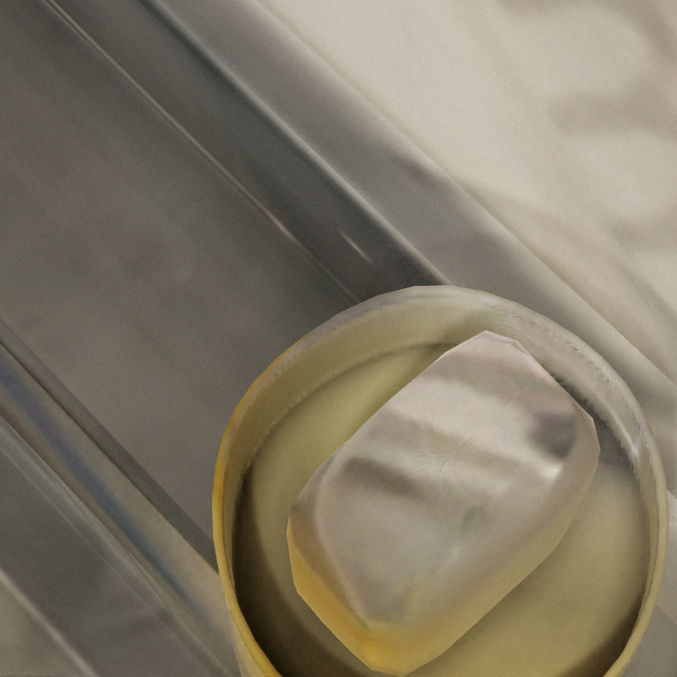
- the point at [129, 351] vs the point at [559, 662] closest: the point at [559, 662]
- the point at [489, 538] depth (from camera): 38.4 cm
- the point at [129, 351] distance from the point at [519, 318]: 21.3 cm
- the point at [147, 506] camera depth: 63.3 cm
